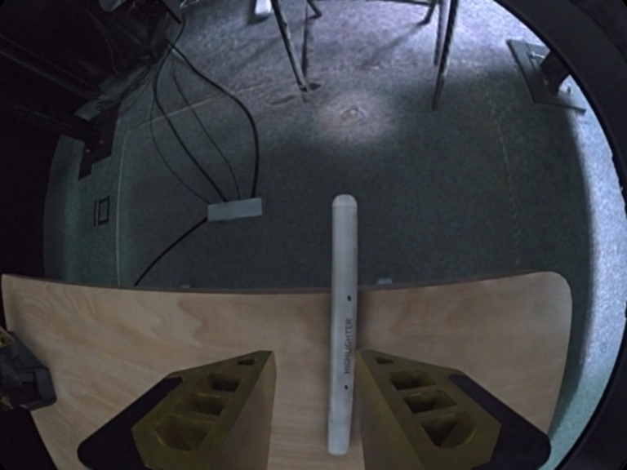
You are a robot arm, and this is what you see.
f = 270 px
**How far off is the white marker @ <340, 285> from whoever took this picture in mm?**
About 123 millimeters.

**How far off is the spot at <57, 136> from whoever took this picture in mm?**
About 820 millimeters.

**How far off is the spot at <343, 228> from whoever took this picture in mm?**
About 124 millimeters.

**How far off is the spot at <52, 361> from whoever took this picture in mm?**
About 197 millimeters.

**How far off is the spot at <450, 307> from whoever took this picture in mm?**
About 123 millimeters.

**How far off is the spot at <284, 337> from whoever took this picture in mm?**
About 139 millimeters.

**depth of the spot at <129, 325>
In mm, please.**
About 164 millimeters.

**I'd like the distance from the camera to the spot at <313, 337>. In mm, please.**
About 136 millimeters.

